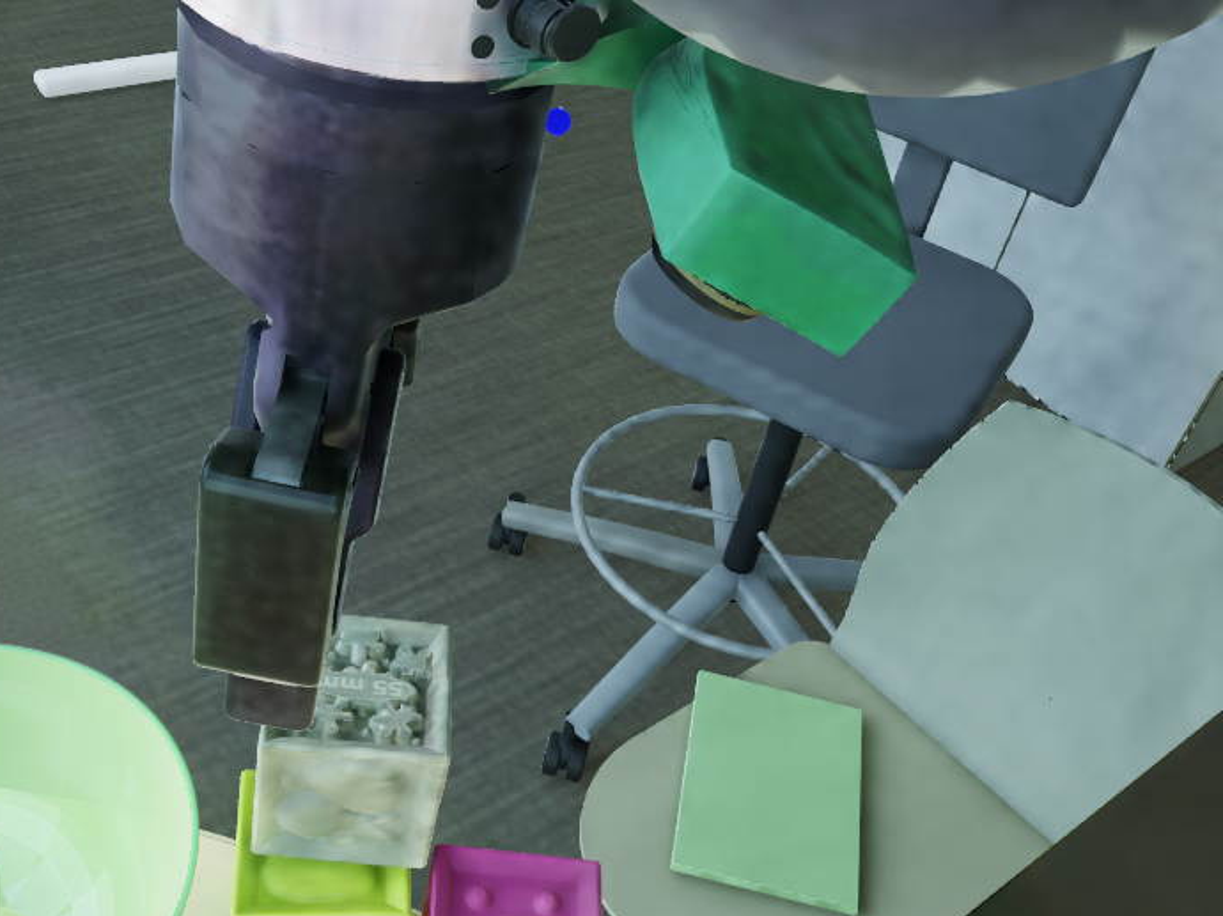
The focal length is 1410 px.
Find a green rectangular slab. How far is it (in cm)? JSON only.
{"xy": [768, 808], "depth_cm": 133.1}
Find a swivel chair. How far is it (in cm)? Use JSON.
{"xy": [757, 364], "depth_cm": 154.7}
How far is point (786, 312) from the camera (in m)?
0.246
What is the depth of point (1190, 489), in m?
1.205
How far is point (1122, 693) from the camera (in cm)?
128.4
